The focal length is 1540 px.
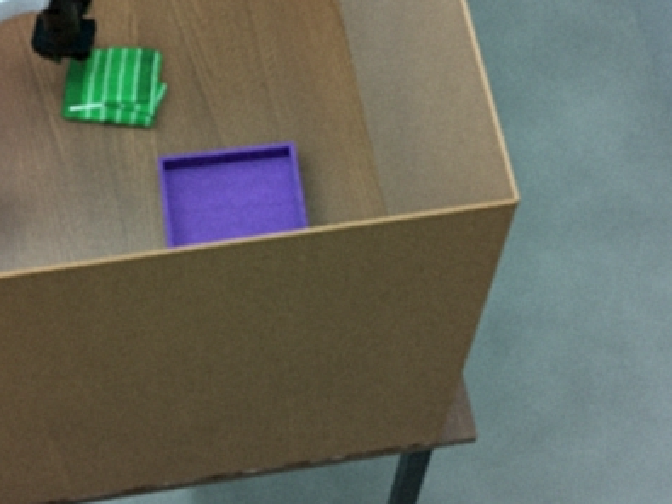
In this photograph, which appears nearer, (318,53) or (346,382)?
(346,382)

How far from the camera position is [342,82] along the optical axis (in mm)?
2744

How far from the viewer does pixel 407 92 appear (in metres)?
2.29

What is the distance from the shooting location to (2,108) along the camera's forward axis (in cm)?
268.7

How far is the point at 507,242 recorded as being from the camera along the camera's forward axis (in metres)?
3.45

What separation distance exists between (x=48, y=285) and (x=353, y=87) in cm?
114.3

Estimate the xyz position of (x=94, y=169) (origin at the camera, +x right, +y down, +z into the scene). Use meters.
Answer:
(-0.417, -0.142, 2.642)

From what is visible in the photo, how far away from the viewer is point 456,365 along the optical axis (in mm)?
2166

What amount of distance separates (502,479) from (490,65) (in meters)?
1.01

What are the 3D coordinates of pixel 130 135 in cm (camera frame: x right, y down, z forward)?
(-35.9, -20.4, 267.5)

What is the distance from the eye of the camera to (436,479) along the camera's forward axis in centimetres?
320.1

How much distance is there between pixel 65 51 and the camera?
2.56m

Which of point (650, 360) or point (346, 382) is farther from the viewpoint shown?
point (650, 360)

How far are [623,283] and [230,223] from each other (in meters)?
1.16

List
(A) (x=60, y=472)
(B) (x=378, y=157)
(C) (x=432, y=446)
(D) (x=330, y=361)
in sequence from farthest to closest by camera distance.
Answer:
(B) (x=378, y=157) → (C) (x=432, y=446) → (A) (x=60, y=472) → (D) (x=330, y=361)

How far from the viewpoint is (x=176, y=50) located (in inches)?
108.56

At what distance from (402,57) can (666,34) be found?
1.45 meters
